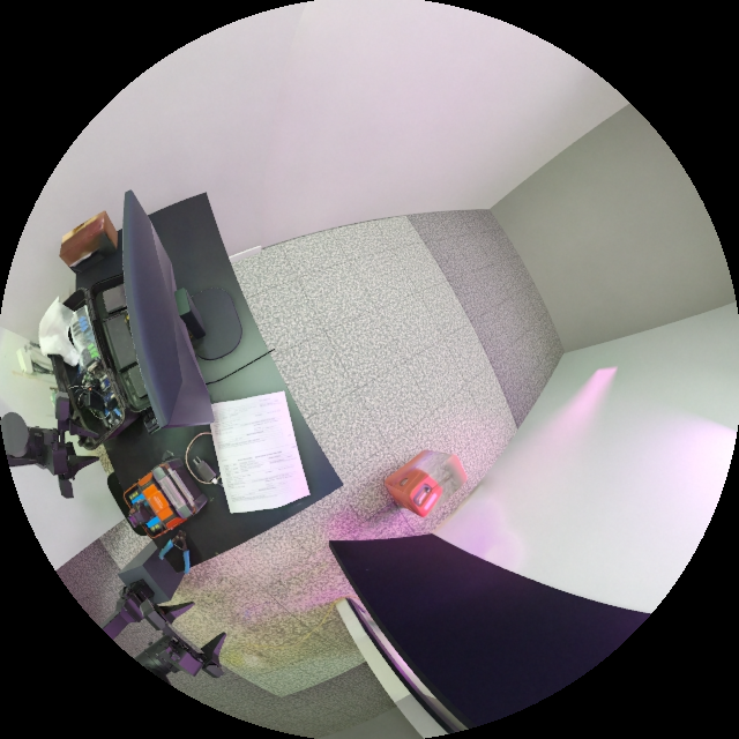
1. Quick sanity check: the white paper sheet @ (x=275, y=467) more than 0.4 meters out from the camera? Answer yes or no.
Yes
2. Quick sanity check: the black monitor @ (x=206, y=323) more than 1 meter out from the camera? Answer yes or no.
No
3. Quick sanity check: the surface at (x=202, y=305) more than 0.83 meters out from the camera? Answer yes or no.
No
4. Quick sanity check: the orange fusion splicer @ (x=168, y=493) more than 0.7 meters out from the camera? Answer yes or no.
No
